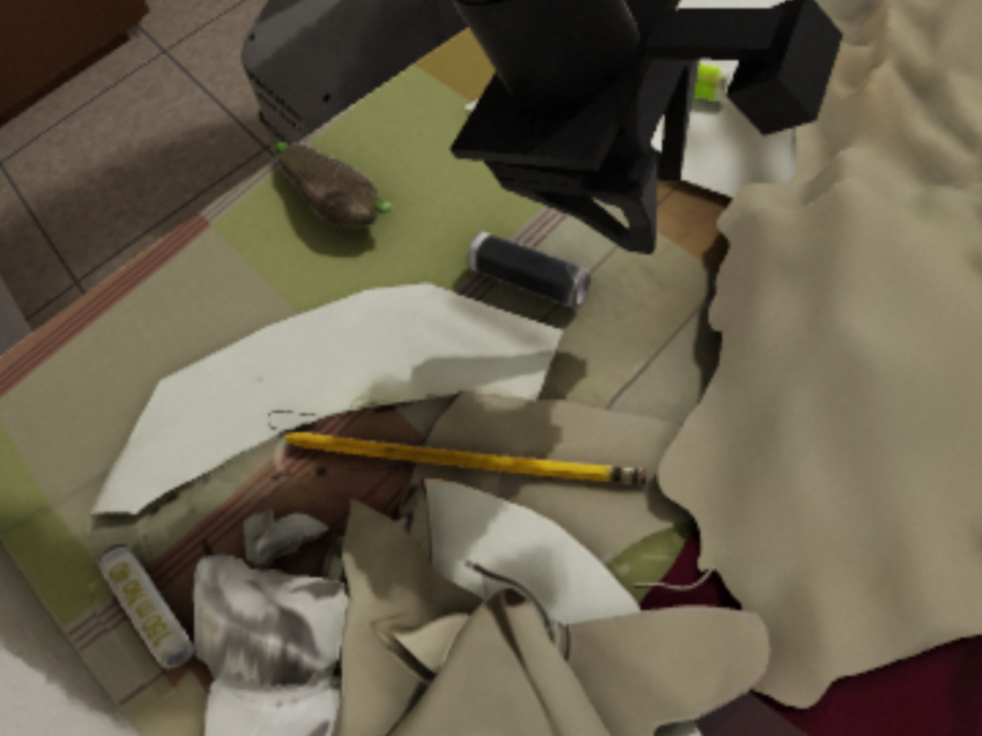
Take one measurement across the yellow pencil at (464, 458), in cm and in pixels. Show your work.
Real size ≈ 17.8 cm
Edges: (284, 439), (645, 477)
Apparent size = √((645 − 284)² + (477 − 439)²) = 363 px
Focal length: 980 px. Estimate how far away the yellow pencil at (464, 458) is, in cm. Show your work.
Depth = focal length × real size / apparent size = 980 × 17.8 / 363 = 48.1 cm
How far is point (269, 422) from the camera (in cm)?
50.2
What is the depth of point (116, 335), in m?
0.56
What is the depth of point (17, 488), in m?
0.51
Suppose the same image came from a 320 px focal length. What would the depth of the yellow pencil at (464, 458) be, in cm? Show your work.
Depth = focal length × real size / apparent size = 320 × 17.8 / 363 = 15.7 cm
